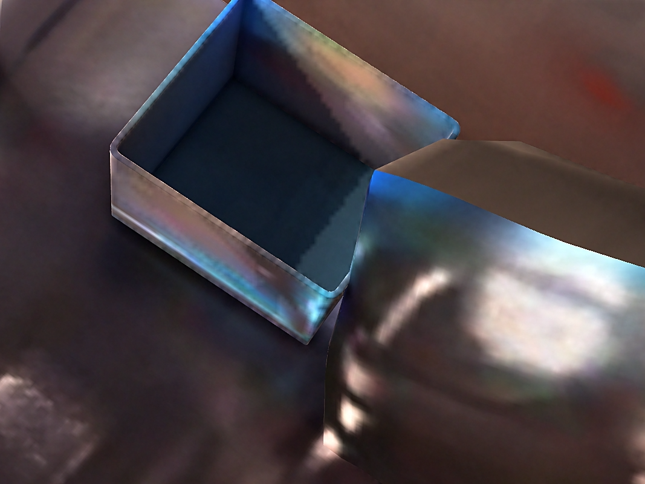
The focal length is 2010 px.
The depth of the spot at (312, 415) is 159 centimetres.
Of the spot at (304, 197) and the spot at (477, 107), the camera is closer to the spot at (304, 197).
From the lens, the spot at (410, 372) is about 152 centimetres away.
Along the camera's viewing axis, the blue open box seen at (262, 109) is 169 centimetres out.
